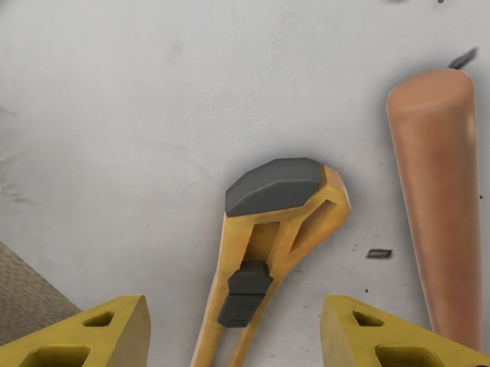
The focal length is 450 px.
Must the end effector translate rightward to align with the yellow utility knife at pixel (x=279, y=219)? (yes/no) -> yes
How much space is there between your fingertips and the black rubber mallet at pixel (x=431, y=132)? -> approximately 6.5 cm
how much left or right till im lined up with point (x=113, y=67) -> 3.1 cm to the left
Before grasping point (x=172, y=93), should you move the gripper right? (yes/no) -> no
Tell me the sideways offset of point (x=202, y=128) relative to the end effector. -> 1.0 cm to the left
